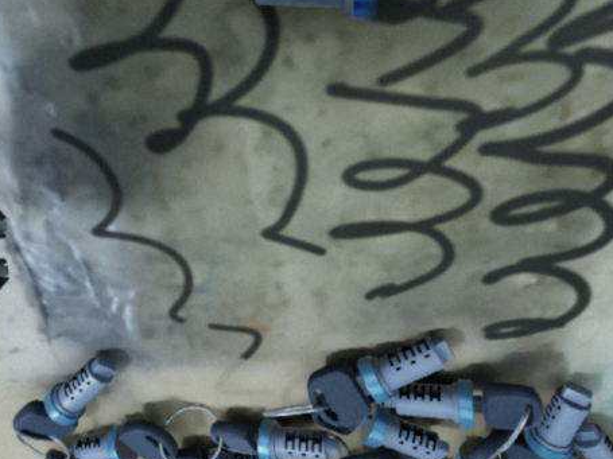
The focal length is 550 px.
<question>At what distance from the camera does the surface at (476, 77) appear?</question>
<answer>158 mm.</answer>
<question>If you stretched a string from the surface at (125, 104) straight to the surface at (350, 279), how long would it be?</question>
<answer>98 mm.</answer>
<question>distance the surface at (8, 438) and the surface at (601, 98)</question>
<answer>279 mm.</answer>
